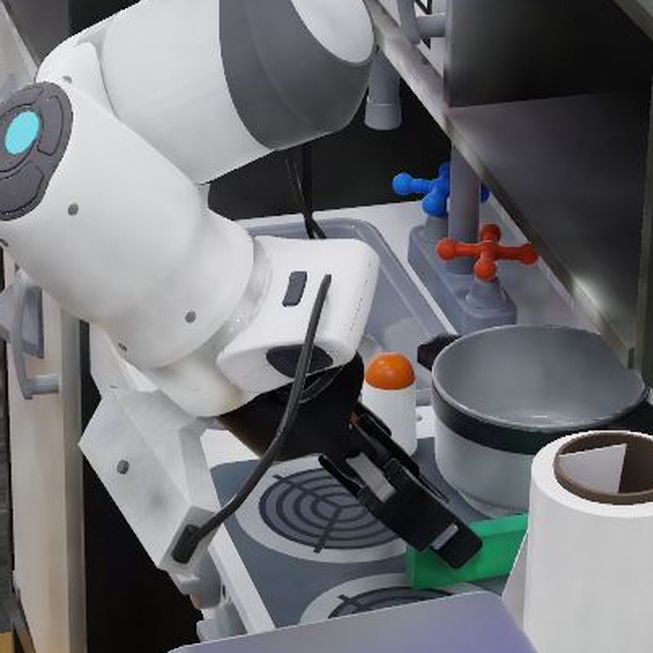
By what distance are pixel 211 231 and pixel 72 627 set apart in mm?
751

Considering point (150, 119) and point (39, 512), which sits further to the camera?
point (39, 512)

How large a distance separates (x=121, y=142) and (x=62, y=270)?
6.7 centimetres

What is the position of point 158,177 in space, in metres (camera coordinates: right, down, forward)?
(-0.080, -0.071, 1.572)

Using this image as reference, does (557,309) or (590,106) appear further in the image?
(557,309)

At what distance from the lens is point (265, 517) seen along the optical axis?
1.825 m

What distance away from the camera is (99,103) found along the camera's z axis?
160.2 cm

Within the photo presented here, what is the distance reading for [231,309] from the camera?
5.246 ft

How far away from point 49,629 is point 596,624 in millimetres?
1373

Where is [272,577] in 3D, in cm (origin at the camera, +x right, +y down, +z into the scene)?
(-2.9, 13.5, 176.9)

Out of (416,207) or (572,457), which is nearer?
(572,457)

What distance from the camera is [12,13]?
2.291 meters

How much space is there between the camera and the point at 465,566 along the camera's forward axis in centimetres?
176.2

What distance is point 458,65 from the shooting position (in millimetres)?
1822

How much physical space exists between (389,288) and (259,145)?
483 mm

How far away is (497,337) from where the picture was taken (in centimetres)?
189.8

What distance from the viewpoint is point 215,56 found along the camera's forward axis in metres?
1.580
